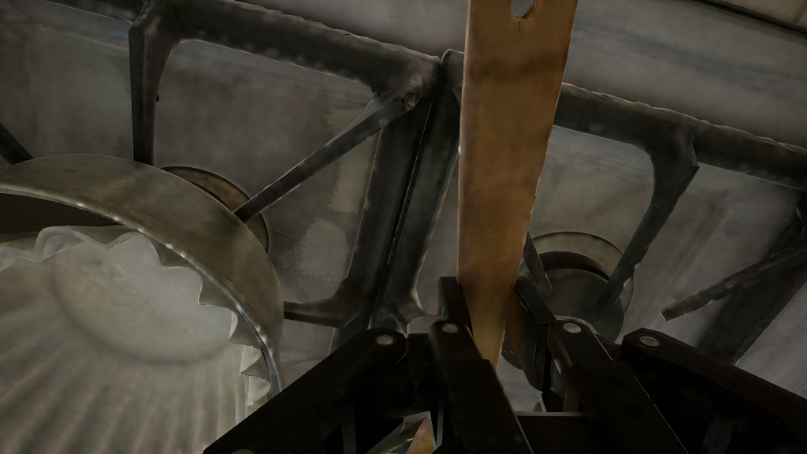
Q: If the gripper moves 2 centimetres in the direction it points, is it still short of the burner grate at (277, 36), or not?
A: yep
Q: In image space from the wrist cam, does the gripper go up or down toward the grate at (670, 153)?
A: up
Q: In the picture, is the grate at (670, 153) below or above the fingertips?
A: above
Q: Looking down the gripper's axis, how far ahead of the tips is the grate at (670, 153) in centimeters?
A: 4.8 centimetres
